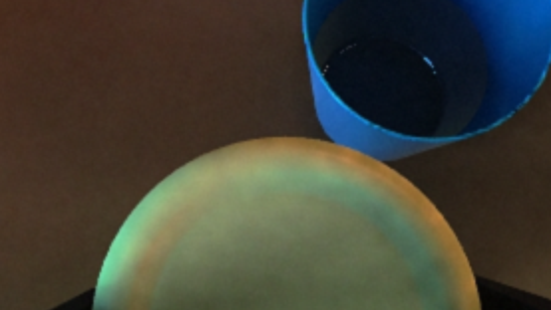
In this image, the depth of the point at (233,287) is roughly 9.9 cm.
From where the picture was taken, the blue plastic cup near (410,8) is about 27.7 cm away.
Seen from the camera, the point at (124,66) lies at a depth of 31.1 cm.
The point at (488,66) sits 27.4 cm from the camera.
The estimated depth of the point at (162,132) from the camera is 30.5 cm.
